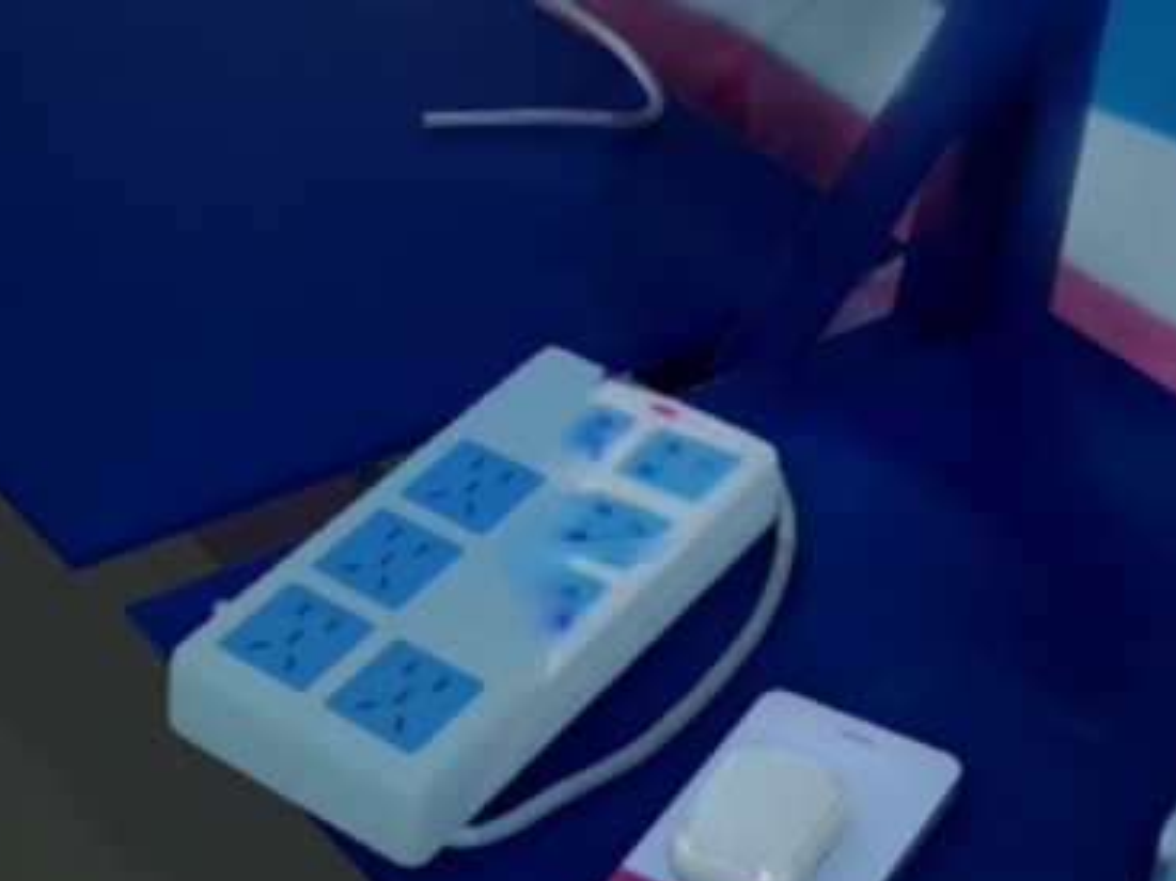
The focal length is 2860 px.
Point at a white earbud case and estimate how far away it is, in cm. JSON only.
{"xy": [793, 815], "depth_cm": 82.2}
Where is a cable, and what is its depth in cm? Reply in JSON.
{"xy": [463, 116], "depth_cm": 119.4}
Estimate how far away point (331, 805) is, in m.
0.85
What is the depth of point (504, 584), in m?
0.90
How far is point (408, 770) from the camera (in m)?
0.83
